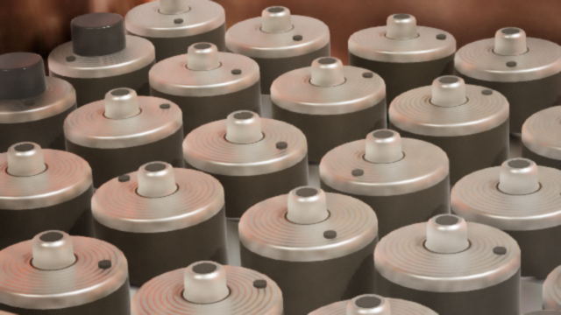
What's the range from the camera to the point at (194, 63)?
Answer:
0.528 m.
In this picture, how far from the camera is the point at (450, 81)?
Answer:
0.489 m.
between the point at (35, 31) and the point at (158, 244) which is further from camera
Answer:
The point at (35, 31).
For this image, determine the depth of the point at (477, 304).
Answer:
0.393 m.
